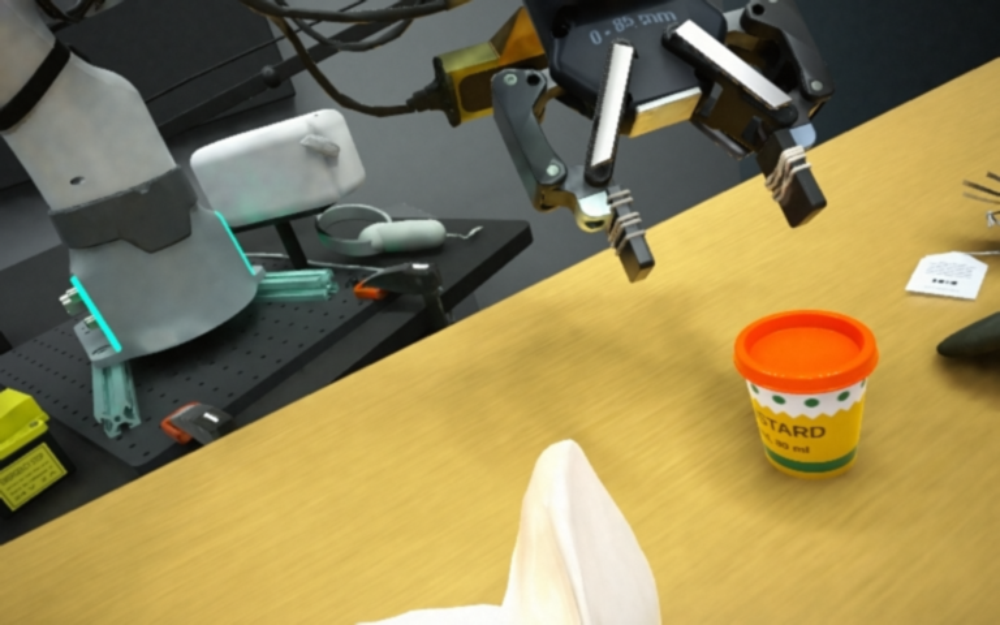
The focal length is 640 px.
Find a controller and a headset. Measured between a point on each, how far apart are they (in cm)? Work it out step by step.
Controller: pixel (406, 241), depth ≈ 73.9 cm
Headset: pixel (249, 176), depth ≈ 67.5 cm
Gap across the image ≈ 17.0 cm
Depth gap = 73.9 - 67.5 = 6.4 cm
Total distance = √(gap across the image² + depth gap²) = √(17.0² + 6.4²) = 18.2 cm
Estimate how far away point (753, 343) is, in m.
0.267
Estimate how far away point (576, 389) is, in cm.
36.2
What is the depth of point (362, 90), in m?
1.908
